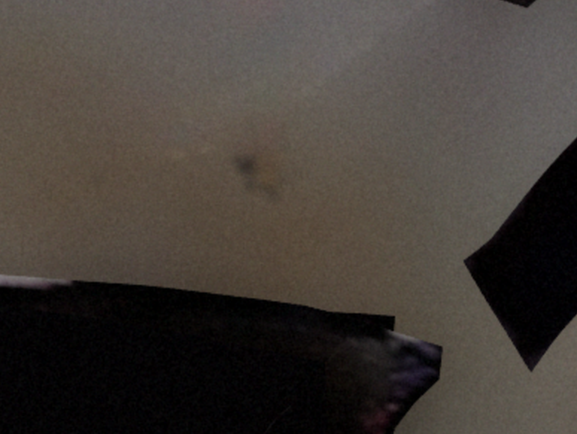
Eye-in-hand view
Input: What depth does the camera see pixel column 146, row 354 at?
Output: Approx. 172 mm
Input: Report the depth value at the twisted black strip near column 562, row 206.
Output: Approx. 180 mm
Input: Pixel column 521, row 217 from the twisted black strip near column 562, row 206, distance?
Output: Approx. 11 mm
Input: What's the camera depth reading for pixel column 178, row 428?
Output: Approx. 170 mm
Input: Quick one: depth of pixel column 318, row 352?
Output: Approx. 183 mm
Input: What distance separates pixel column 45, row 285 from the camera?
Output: Approx. 185 mm
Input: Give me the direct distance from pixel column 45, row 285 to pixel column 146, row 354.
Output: Approx. 34 mm
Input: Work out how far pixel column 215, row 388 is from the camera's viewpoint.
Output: Approx. 170 mm
